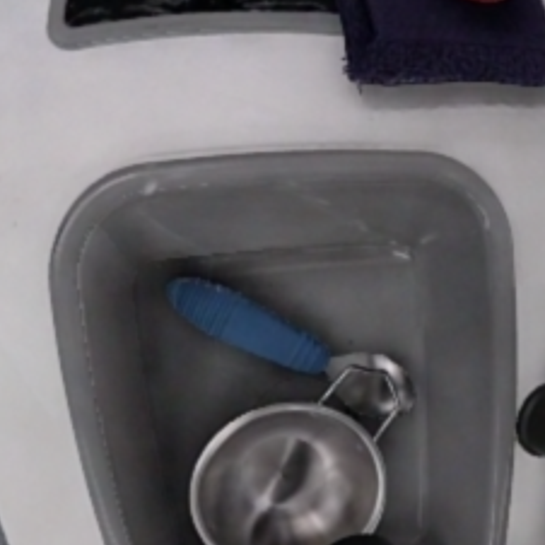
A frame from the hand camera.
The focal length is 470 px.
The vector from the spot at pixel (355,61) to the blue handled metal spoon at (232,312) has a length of 120 mm.
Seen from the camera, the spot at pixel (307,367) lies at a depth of 226 mm.
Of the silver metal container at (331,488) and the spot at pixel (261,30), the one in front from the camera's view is the spot at pixel (261,30).
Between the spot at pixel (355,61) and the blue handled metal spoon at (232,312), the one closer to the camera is the spot at pixel (355,61).
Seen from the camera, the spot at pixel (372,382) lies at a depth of 242 mm.
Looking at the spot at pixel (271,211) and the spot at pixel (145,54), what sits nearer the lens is the spot at pixel (145,54).
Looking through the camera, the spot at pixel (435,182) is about 177 mm away.
